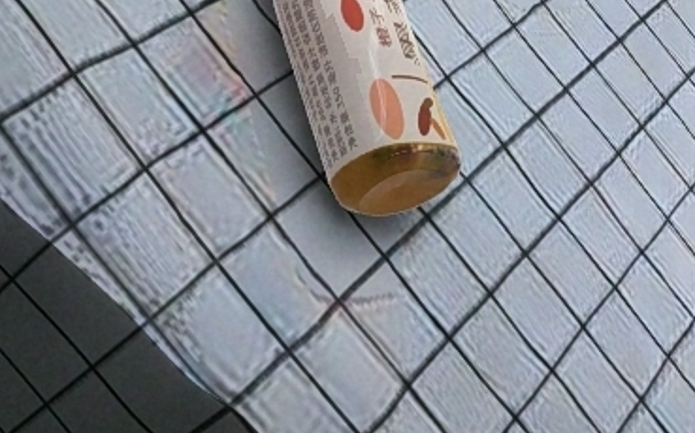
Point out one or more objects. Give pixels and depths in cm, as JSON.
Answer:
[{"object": "drink bottle", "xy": [387, 140], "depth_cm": 51.0}]

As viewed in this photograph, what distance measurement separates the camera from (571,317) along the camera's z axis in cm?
61.0

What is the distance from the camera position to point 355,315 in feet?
1.751

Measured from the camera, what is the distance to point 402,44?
531 mm

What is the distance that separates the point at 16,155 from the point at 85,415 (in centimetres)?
11.3

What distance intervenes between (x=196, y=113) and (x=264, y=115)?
0.035 meters

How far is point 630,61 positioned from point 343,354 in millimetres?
317

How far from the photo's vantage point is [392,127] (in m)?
0.511

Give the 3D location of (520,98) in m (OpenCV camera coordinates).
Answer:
(0.096, -0.065, 0.660)

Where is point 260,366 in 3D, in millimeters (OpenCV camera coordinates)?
(-34, 60, 497)

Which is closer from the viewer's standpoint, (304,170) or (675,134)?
(304,170)

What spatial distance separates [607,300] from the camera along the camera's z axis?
0.631 metres

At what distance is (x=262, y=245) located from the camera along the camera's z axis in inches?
20.49

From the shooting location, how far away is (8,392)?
1.750 feet

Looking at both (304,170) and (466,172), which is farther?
(466,172)

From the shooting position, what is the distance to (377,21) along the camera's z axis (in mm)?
528

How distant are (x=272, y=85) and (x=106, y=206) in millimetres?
111

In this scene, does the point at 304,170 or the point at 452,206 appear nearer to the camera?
the point at 304,170
